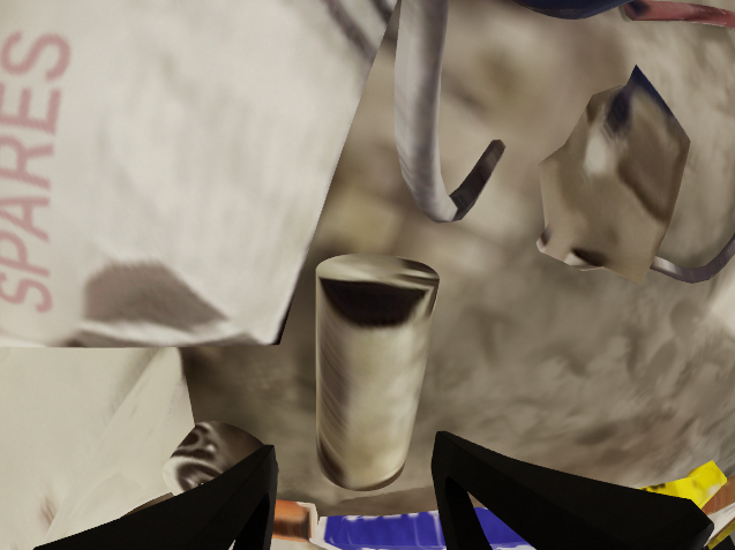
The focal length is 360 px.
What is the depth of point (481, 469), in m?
0.07
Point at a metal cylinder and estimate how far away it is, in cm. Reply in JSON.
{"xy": [370, 405], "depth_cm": 9.0}
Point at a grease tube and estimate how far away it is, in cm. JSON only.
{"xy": [337, 532], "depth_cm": 14.7}
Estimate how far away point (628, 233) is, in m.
0.07
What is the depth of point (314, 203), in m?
0.07
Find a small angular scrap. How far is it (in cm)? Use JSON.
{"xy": [591, 212], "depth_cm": 7.1}
